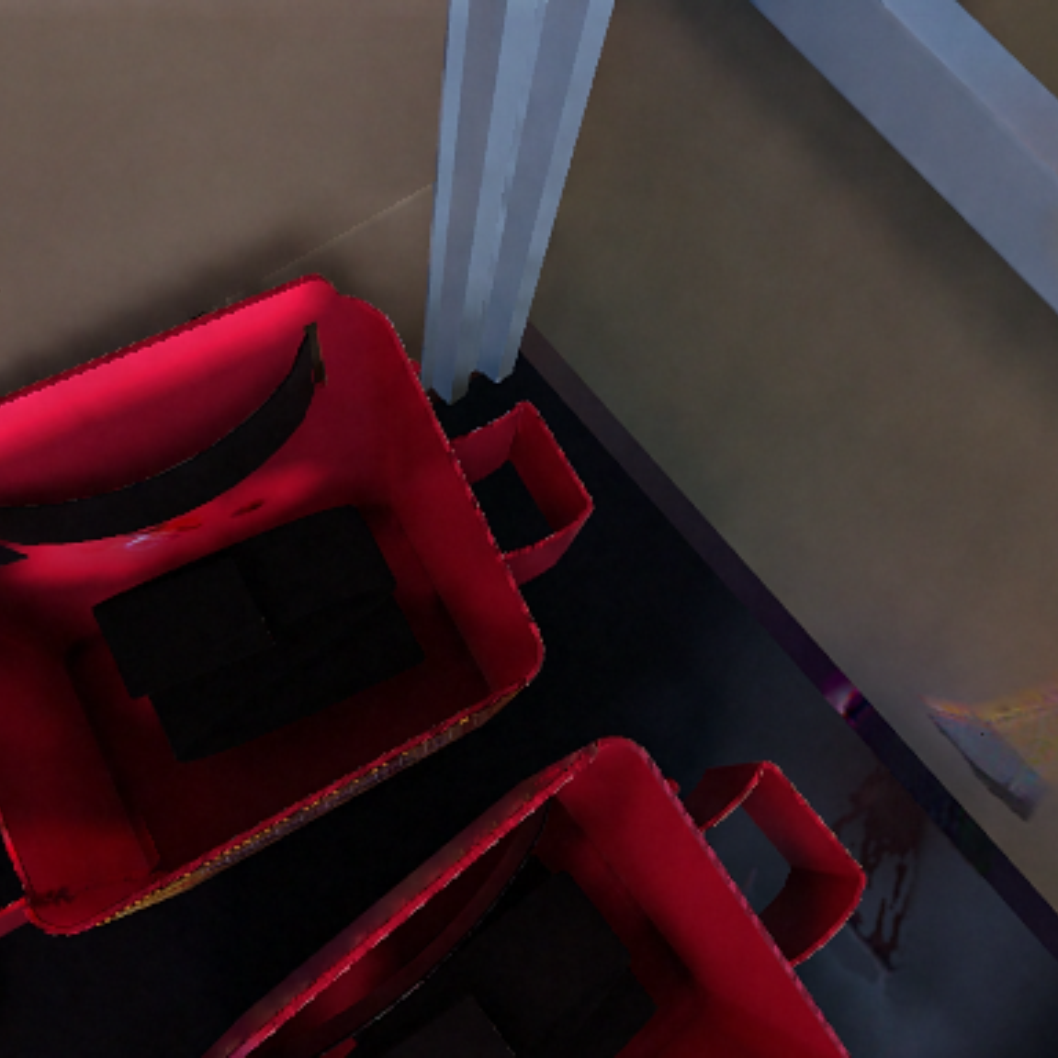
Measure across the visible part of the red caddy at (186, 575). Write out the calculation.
Actual span: about 13.1 cm
Opposite edges: (100, 358), (289, 832)
Span in pixels = sqrt((289 - 100)^2 + (832 - 358)^2) = 510 px
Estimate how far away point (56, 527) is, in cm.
24.2
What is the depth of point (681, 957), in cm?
32.5
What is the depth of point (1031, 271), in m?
0.182
